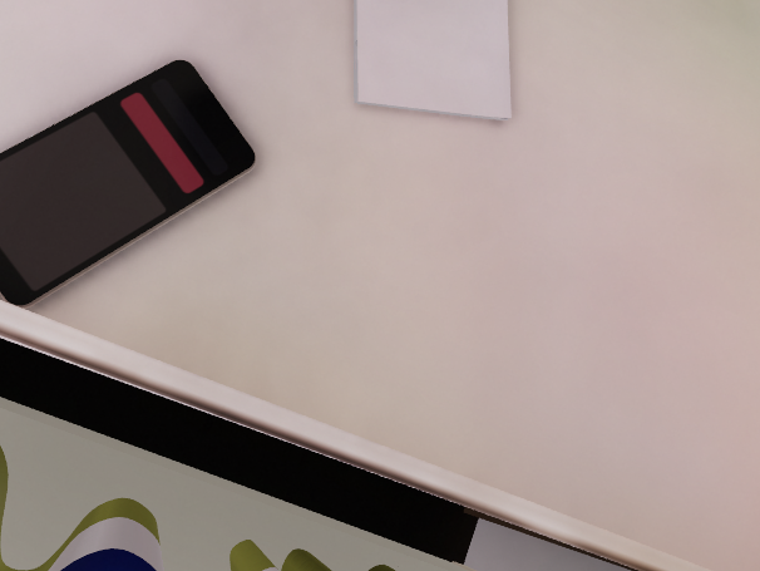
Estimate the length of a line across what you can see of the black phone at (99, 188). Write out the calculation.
True size ≈ 7.6 cm
Opposite edges: (58, 121), (133, 243)
Size in the image = √((133 − 58)² + (243 − 121)²) = 143 px
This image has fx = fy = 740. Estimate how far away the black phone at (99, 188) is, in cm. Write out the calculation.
Distance = focal length × true size / size in the image = 740 × 7.6 / 143 = 39.3 cm
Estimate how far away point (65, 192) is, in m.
0.39
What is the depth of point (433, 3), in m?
0.49
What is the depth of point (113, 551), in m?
0.51
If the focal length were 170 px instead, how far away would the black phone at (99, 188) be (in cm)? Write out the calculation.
Distance = focal length × true size / size in the image = 170 × 7.6 / 143 = 9.0 cm
